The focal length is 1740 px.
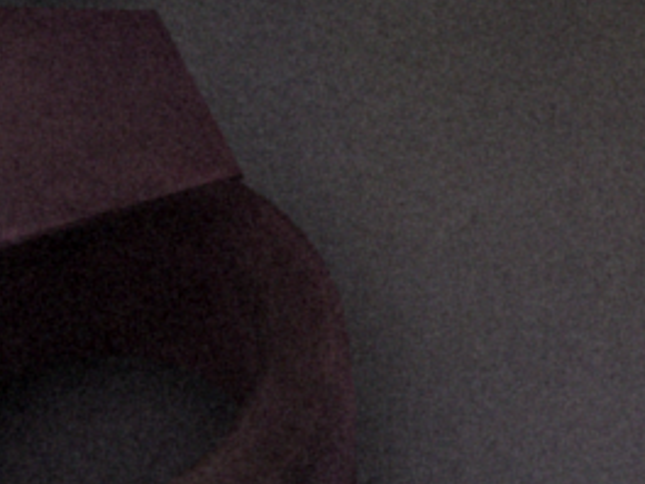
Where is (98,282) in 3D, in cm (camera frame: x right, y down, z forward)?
(-2.8, 0.5, 21.7)

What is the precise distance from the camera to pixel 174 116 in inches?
8.26

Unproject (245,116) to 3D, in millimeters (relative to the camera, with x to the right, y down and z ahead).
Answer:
(-11, -19, 258)

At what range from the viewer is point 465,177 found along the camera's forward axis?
24.8 centimetres

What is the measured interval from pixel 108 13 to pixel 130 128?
0.02 m

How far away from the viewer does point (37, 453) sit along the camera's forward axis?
219 mm

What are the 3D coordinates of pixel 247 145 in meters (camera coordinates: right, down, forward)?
(-0.011, -0.014, 0.254)

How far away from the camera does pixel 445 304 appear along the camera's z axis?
0.23 meters

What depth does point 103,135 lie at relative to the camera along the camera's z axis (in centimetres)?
20.7

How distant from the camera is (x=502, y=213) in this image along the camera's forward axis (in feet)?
0.80

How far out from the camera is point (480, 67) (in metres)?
0.26

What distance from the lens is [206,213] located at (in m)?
0.20

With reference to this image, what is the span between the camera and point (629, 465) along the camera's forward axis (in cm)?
21.4
